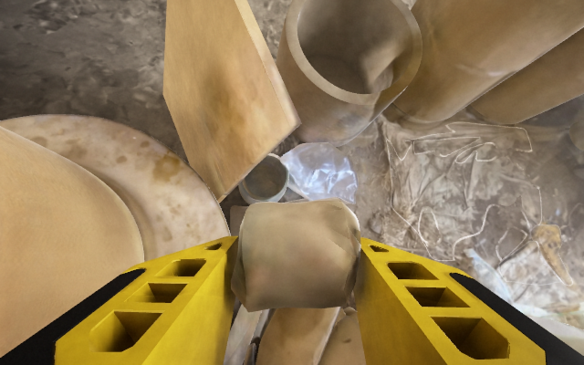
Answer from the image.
### how far is the crumpled flat sheet at (x=432, y=176) from the rounded beige block at (x=319, y=274) in real life
(in centimetres) Reply in plain English.
The segment joining the rounded beige block at (x=319, y=274) and the crumpled flat sheet at (x=432, y=176) has a length of 67.3 centimeters.

### what depth is the rounded beige block at (x=319, y=274) at
(in centimetres) Reply in plain English.
Relative to the camera, the rounded beige block at (x=319, y=274) sits at a depth of 7.3 centimeters.

### Which has the larger distance to the camera, the clear plastic bag at (x=318, y=161) or the crumpled flat sheet at (x=432, y=176)? Reply in plain English.
When the clear plastic bag at (x=318, y=161) and the crumpled flat sheet at (x=432, y=176) are compared by camera distance, the farther is the crumpled flat sheet.

### Looking at this photo, is the spot at (x=572, y=65) or the spot at (x=299, y=83) farther from where the picture was taken? Reply in plain English.
As for the spot at (x=572, y=65) and the spot at (x=299, y=83), the farther away is the spot at (x=572, y=65).

### How much more distant from the viewpoint is the spot at (x=368, y=97) than the spot at (x=214, y=281) (centimetres)? Reply in plain English.
The front-to-back separation from the spot at (x=214, y=281) back to the spot at (x=368, y=97) is 32.5 centimeters.

### What distance separates the spot at (x=286, y=327) from the camera (centimetres)? Reply in plain English.
The image puts the spot at (x=286, y=327) at a depth of 42.2 centimeters.

### Measure how far the clear plastic bag at (x=318, y=161) and the spot at (x=572, y=65) are from each other. (in centimetres) Reply in plain English.
The 3D distance between the clear plastic bag at (x=318, y=161) and the spot at (x=572, y=65) comes to 56.6 centimeters.

### How far apart are the spot at (x=286, y=327) and the spot at (x=299, y=83) in real space, point to point (centimetres)? Reply in plain English.
The direct distance between the spot at (x=286, y=327) and the spot at (x=299, y=83) works out to 44.2 centimeters.

